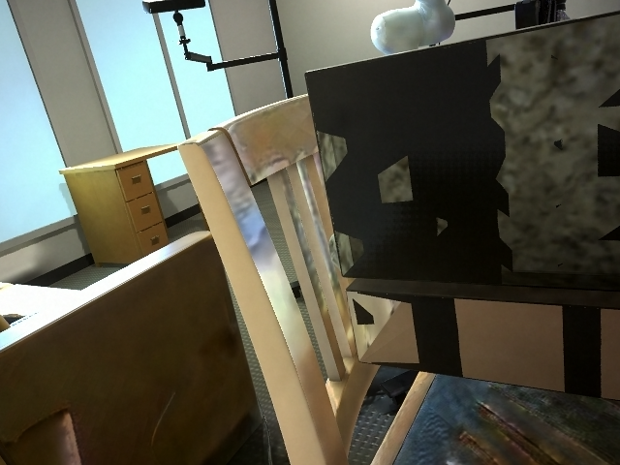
Could you estimate how far the point at x=528, y=126 is from the camera?
A: 20 inches
B: 14 inches
C: 10 inches
D: 7 inches
C
What's the camera depth reading for the point at x=285, y=65?
A: 31 inches
B: 15 inches
C: 66 inches
C
Compared with the point at x=384, y=159, is the point at x=251, y=202 closer to the camera?
A: No
B: Yes
A
